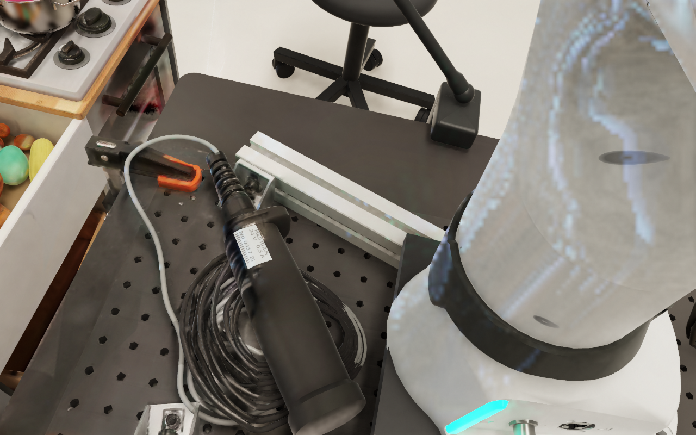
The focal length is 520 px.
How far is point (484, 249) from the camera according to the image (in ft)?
0.846

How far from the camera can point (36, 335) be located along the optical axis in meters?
0.907

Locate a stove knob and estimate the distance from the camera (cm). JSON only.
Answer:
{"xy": [67, 54], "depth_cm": 75.7}

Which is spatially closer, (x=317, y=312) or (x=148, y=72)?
(x=317, y=312)

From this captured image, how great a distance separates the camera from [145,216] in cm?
47.3

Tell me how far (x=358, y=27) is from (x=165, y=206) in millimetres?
964

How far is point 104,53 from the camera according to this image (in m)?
0.794

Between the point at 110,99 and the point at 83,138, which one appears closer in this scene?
the point at 83,138

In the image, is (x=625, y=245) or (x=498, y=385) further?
(x=498, y=385)

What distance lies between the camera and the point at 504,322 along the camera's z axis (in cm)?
26.9

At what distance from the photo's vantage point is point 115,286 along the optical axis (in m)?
0.452

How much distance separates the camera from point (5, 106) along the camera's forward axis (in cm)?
75.3

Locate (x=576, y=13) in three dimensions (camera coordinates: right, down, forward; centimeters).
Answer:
(8.3, -7.4, 19.1)

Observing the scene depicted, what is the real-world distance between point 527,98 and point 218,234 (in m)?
0.347

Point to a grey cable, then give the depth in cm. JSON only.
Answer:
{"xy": [156, 140], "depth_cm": 49.2}

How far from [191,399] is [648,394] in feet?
1.051

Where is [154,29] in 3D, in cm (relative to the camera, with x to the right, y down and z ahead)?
(-36.0, -34.9, 97.1)

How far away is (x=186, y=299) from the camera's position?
17.23 inches

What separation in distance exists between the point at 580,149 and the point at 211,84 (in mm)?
502
